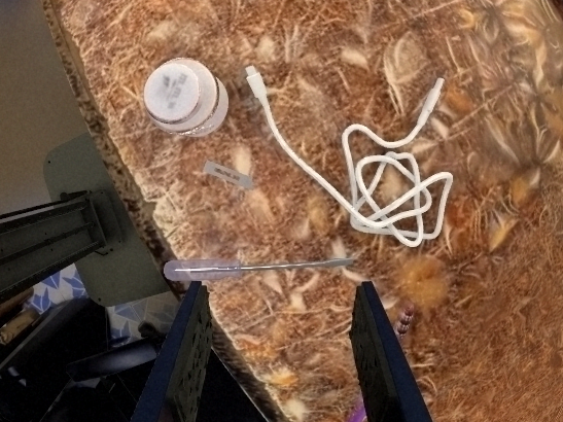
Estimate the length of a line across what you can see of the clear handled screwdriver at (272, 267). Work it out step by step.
Actual span ≈ 14.2 cm
Endpoints: (163, 271), (345, 265)
Span in the image = sqrt((345 - 163)^2 + (271 - 265)^2) = 182 px
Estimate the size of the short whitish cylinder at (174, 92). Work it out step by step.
Actual span ≈ 3.9 cm
Endpoints: (151, 116), (195, 73)
Span in the image = sqrt((195 - 151)^2 + (116 - 73)^2) = 62 px
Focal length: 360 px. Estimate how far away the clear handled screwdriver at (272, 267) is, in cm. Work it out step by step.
Distance from the camera = focal length * actual span / span in the image = 360 * 14.2 / 182 = 28.1 cm
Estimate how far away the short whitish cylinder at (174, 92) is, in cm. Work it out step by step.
Distance from the camera = focal length * actual span / span in the image = 360 * 3.9 / 62 = 22.6 cm
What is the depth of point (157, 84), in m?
0.22
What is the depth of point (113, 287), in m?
0.98
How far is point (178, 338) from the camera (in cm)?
9.5
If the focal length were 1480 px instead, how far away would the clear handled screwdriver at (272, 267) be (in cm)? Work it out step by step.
Distance from the camera = focal length * actual span / span in the image = 1480 * 14.2 / 182 = 115.5 cm
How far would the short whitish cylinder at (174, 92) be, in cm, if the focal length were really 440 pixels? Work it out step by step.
Distance from the camera = focal length * actual span / span in the image = 440 * 3.9 / 62 = 27.7 cm
